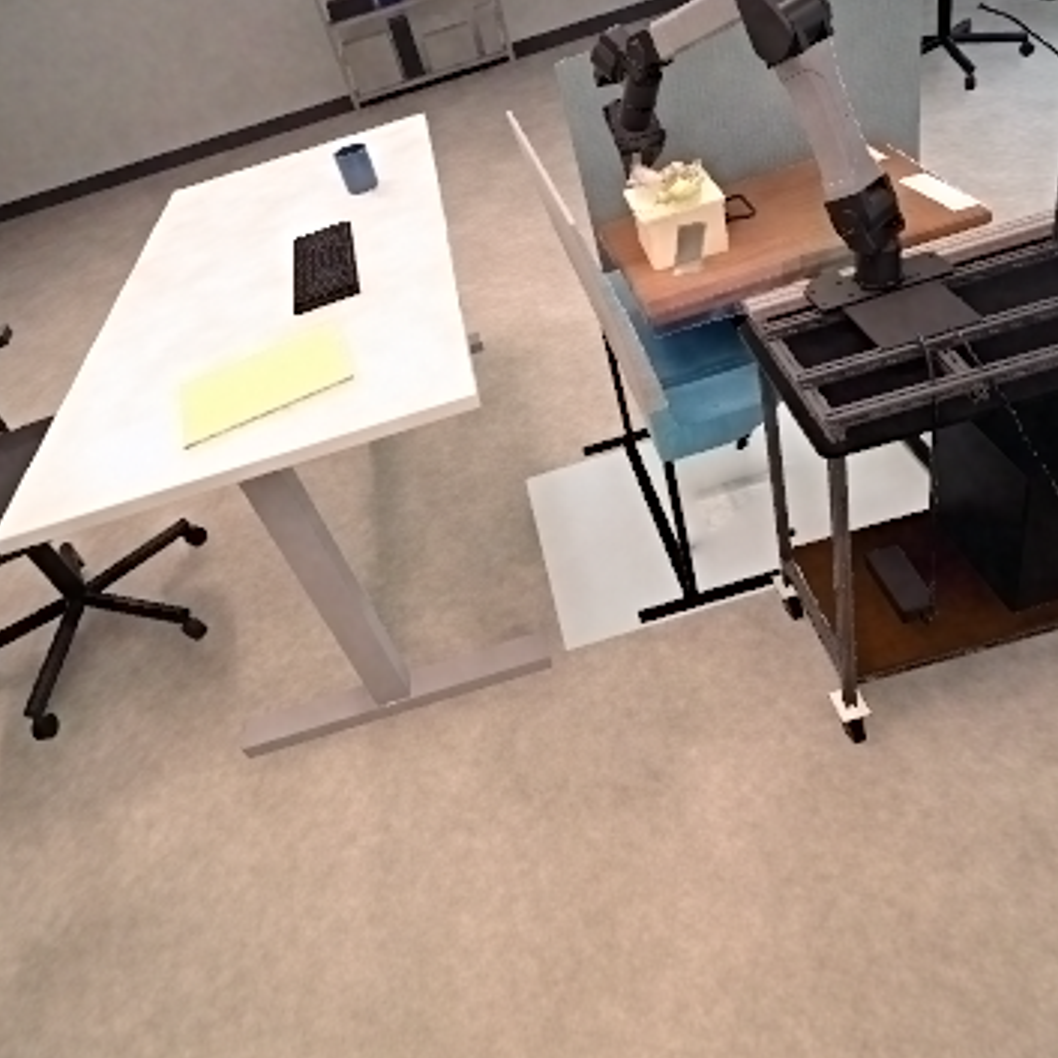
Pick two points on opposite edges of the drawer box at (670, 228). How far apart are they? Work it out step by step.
Physical size ≈ 15.1 cm
Edges: (639, 237), (724, 213)
Size in the image = √((724 − 639)² + (237 − 213)²) = 88 px
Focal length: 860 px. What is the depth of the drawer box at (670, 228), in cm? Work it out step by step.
Distance = focal length × physical size ÷ size in the image = 860 × 15.1 ÷ 88 = 147.6 cm
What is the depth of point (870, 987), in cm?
118.5
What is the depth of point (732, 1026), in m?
1.190
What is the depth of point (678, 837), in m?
1.409
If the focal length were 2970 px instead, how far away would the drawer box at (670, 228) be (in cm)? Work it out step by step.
Distance = focal length × physical size ÷ size in the image = 2970 × 15.1 ÷ 88 = 509.6 cm
